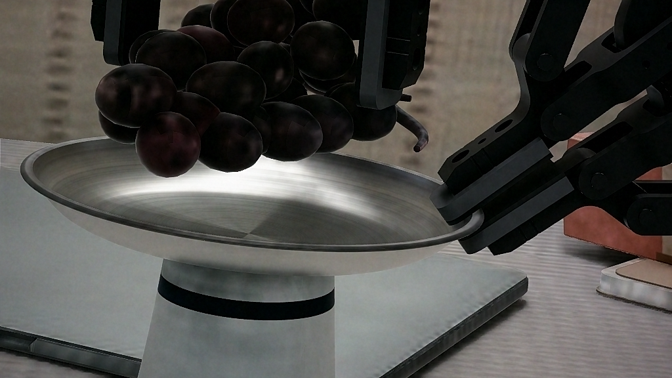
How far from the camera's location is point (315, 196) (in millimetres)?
684

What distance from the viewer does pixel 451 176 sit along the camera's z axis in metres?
0.632

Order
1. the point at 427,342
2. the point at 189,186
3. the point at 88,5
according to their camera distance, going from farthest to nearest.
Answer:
the point at 88,5, the point at 427,342, the point at 189,186

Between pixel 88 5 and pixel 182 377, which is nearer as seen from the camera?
pixel 182 377

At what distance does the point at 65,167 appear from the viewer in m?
0.653

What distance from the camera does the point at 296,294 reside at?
2.028 feet

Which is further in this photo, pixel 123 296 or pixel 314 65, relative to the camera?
pixel 123 296

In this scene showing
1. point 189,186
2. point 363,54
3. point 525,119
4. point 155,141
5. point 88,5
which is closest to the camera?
point 155,141

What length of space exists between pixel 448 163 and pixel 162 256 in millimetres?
103

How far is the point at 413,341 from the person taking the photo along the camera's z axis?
793 mm

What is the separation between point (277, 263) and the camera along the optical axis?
0.576m

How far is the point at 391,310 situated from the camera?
825mm

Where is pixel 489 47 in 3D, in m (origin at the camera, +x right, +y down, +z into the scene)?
(0.089, -0.082, 1.228)

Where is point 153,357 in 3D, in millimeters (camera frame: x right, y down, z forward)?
(-54, 50, 630)

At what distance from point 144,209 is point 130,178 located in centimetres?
2.6

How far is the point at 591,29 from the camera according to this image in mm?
1231

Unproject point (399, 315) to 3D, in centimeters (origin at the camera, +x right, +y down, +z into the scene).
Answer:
(2.5, 4.9, 82.0)

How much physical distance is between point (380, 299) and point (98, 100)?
0.291 meters

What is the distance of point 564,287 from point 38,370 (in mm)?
275

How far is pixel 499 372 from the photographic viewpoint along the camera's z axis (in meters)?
0.803

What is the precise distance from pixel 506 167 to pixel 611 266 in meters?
0.320

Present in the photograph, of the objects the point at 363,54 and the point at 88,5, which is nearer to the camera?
the point at 363,54

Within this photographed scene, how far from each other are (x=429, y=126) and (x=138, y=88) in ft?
2.237
